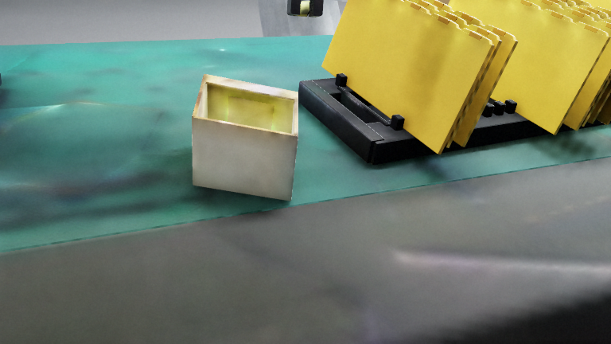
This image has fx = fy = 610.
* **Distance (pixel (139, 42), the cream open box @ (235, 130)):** 37.4 centimeters
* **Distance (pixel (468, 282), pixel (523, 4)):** 36.4 centimeters
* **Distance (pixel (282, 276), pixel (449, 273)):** 12.4 centimeters
